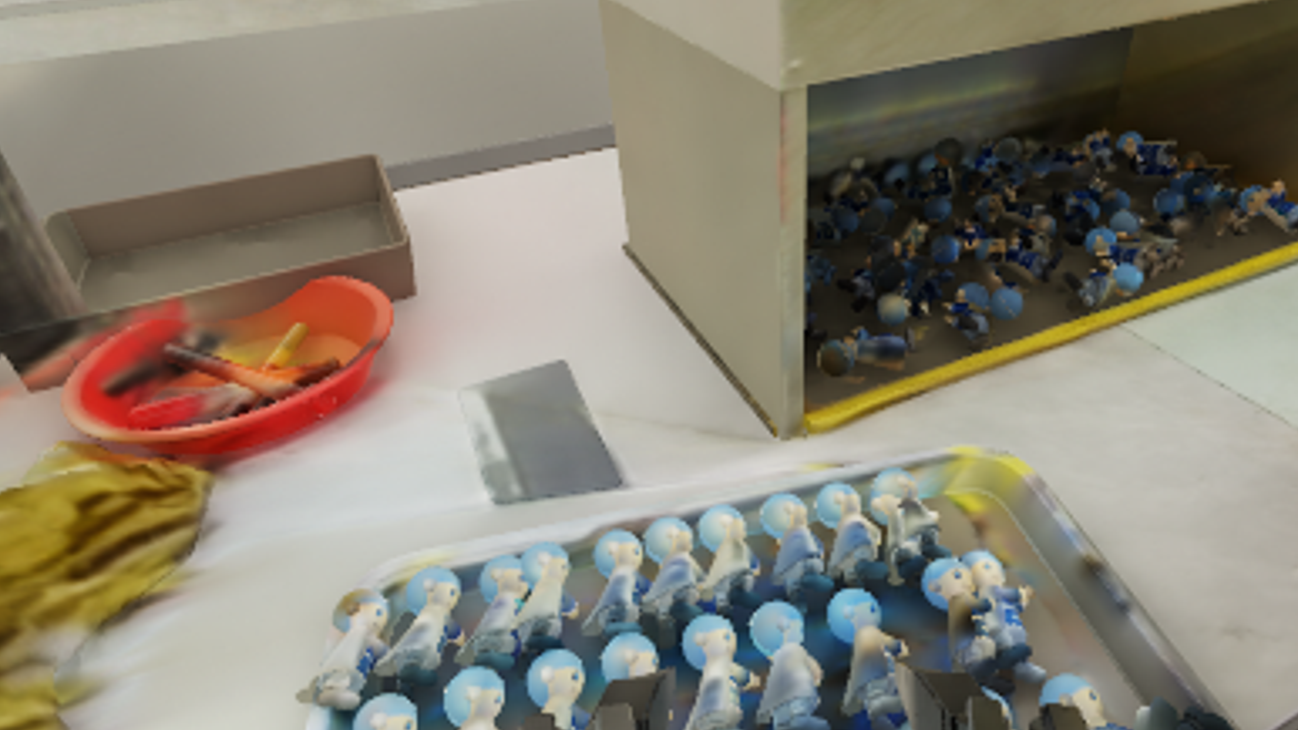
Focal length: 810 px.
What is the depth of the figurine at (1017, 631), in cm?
35.3
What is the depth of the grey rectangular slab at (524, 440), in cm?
49.0
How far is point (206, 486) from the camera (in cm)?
48.2
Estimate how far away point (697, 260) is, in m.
0.557
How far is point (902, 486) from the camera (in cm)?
42.5
